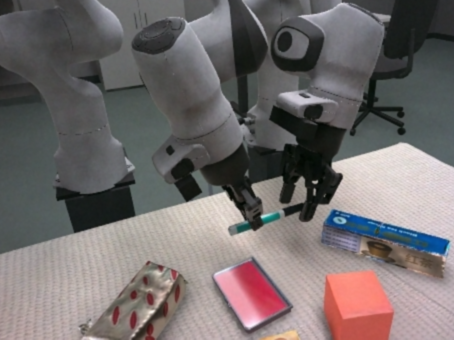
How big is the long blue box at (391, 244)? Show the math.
Actual size ≈ 20.6 cm
Endpoints: (323, 224), (446, 260)
Size in the image = sqrt((446 - 323)^2 + (260 - 224)^2) = 128 px
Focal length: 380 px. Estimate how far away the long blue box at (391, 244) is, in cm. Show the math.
Depth = focal length * actual size / size in the image = 380 * 20.6 / 128 = 61.2 cm
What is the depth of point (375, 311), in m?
0.49
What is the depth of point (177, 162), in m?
0.49
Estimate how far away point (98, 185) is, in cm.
87.0
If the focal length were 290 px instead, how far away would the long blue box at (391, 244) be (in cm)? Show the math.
Depth = focal length * actual size / size in the image = 290 * 20.6 / 128 = 46.7 cm
